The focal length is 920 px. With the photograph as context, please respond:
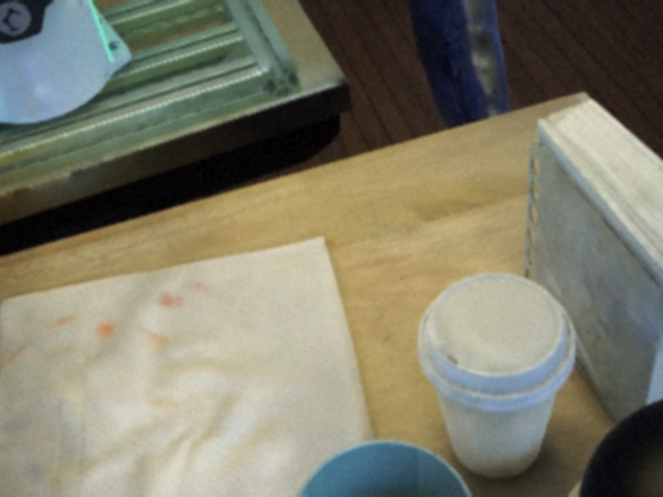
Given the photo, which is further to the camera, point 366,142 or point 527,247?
point 366,142

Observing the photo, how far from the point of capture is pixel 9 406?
2.207ft

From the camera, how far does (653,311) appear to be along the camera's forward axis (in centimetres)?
50.3

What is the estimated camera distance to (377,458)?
0.479 m

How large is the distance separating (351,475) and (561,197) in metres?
0.219

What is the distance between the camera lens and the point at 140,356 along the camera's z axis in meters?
0.690

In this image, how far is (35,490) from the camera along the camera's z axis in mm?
624

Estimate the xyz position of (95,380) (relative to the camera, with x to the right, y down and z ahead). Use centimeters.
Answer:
(-17.4, 9.7, 67.7)

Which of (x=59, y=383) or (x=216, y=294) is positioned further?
(x=216, y=294)

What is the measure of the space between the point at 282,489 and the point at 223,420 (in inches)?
2.65

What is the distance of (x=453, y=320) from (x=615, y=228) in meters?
0.103

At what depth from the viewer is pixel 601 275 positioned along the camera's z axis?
552 mm

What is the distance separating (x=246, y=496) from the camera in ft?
1.977

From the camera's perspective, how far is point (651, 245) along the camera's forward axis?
0.474 metres

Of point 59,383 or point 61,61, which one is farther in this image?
point 61,61

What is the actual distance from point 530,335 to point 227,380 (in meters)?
0.242

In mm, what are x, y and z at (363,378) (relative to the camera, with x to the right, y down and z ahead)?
(23, 93, 658)
